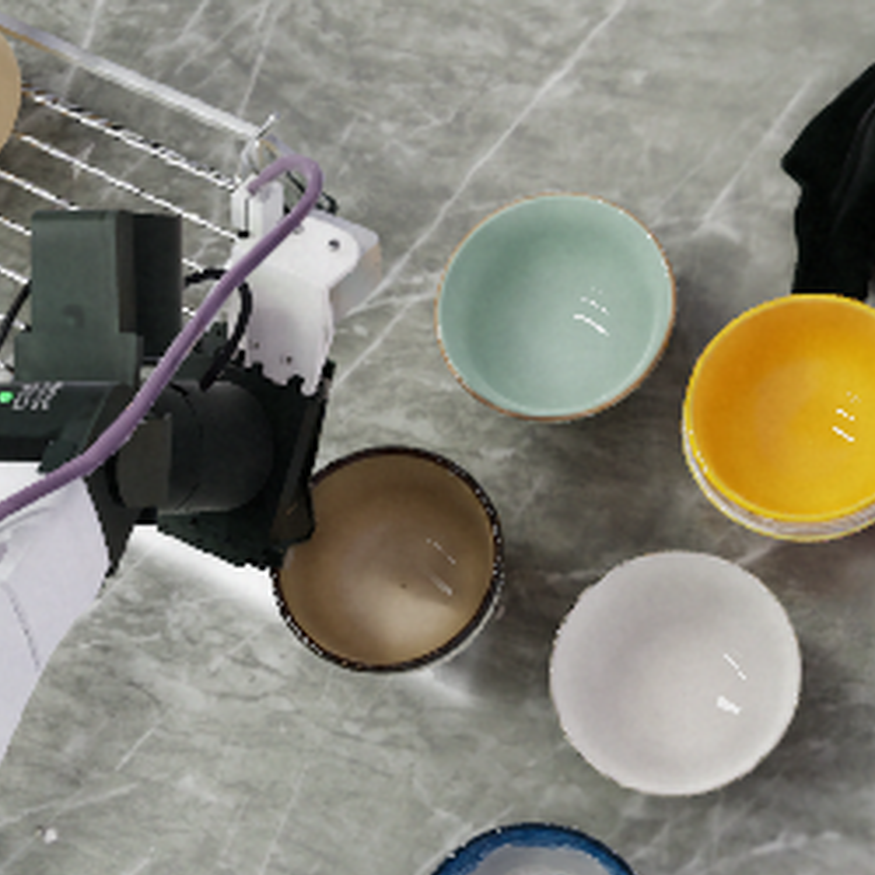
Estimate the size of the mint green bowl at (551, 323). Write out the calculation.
Actual size ≈ 11.8 cm
Edges: (434, 308), (674, 308)
Apparent size = 674 - 434 = 240 px
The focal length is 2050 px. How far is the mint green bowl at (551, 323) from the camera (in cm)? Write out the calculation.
Depth = focal length · actual size / apparent size = 2050 · 11.8 / 240 = 100.8 cm
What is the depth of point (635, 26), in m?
1.09
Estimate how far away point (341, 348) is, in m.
1.10
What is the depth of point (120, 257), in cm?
79.8
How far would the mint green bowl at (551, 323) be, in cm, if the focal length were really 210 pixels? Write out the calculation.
Depth = focal length · actual size / apparent size = 210 · 11.8 / 240 = 10.3 cm
